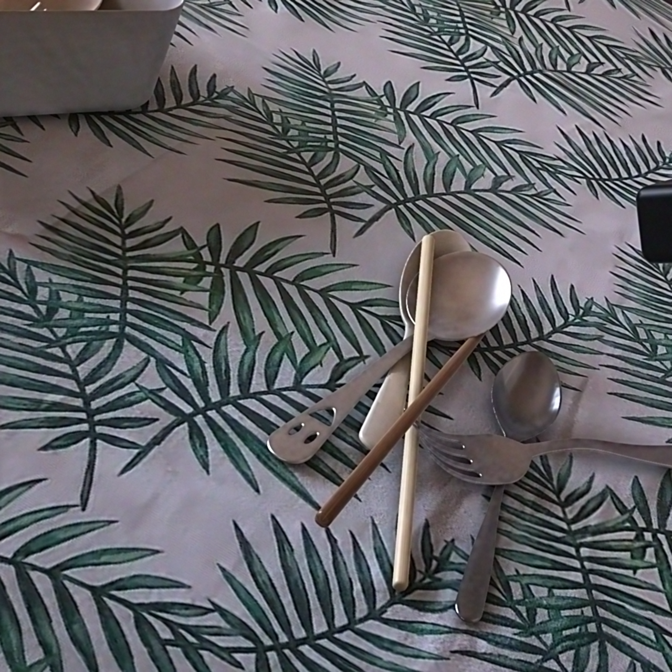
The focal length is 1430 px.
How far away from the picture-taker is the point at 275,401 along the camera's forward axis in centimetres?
56.2

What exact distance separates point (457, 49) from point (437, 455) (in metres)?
0.410

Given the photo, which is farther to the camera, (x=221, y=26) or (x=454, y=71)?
(x=454, y=71)

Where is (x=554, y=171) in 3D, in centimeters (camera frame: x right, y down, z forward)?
(12.3, -9.3, 81.0)

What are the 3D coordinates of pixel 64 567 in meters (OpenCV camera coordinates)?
(-0.087, 0.074, 0.458)

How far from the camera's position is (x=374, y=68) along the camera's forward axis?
0.827 metres

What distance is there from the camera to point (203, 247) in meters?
0.625

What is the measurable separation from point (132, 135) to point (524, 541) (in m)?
0.269

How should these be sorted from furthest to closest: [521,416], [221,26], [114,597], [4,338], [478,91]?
1. [478,91]
2. [221,26]
3. [521,416]
4. [4,338]
5. [114,597]

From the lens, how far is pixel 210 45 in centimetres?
77.1

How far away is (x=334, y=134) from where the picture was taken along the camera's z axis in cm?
74.8

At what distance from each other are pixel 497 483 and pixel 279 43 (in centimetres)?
33.9

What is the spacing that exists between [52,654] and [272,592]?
0.084 meters

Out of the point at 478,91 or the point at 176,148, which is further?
the point at 478,91

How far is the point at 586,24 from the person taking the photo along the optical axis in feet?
3.301

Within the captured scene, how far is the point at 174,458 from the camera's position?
516 mm

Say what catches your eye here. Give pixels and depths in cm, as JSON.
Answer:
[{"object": "steel fork", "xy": [505, 452], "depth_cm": 58.0}, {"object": "brown wooden chopstick", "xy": [324, 522], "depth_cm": 45.5}, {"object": "steel spoon", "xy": [532, 409], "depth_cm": 61.5}]

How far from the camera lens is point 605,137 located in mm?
871
